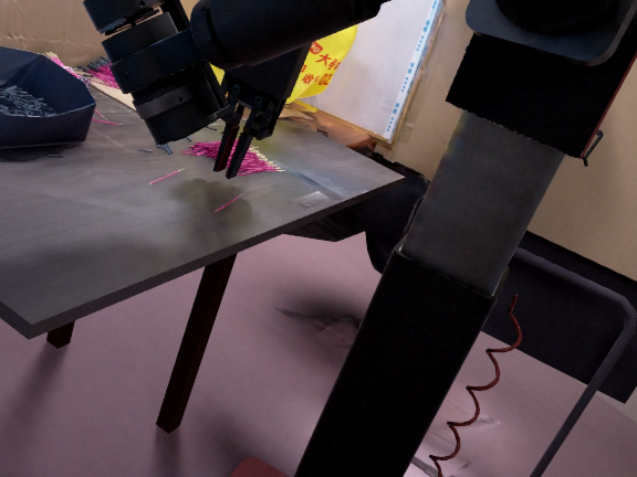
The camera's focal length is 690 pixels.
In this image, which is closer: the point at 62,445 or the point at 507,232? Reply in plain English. Going with the point at 507,232.
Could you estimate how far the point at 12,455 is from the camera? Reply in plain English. Depth: 1.38m.
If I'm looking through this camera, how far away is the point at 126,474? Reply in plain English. Its depth is about 1.43m.
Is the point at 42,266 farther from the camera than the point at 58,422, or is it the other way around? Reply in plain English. The point at 58,422 is the more distant one.
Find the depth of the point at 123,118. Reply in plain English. About 1.09m.
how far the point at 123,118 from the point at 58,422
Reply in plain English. About 0.76m, straight-line.
